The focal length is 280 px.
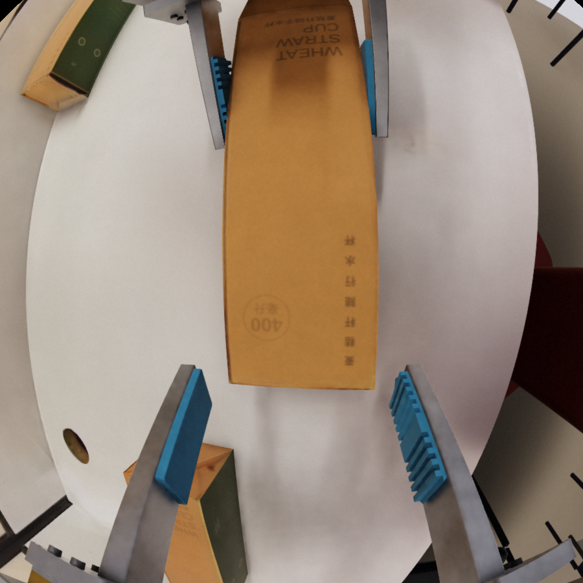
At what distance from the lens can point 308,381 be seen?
0.12m

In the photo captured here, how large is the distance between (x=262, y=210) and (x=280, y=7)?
132 millimetres

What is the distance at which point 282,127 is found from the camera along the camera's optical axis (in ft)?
0.37

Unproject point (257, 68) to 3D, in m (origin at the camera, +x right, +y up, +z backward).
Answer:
(-0.018, 0.113, -0.113)

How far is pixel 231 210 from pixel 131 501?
0.11m

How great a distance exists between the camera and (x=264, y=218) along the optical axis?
11.7 cm

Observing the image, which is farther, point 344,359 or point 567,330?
point 567,330

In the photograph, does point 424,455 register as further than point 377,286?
No

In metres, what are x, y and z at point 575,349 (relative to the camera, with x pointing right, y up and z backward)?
(0.241, -0.045, -0.150)

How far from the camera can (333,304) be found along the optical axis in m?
0.11

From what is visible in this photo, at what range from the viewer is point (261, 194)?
116 millimetres

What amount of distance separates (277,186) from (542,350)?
284mm

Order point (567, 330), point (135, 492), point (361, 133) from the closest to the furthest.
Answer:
point (135, 492) < point (361, 133) < point (567, 330)

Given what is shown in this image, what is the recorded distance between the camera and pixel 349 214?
0.11 m

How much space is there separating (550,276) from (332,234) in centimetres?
25.9

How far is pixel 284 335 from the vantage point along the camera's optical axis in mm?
119

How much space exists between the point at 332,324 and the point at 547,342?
24.6cm

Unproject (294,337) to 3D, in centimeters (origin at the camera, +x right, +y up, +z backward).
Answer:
(0.1, -1.9, -11.8)

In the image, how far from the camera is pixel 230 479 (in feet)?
0.62

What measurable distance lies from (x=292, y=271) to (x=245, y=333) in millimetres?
34

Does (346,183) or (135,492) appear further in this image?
(346,183)

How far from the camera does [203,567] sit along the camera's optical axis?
0.14m

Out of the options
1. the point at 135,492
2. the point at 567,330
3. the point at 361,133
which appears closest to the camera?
the point at 135,492
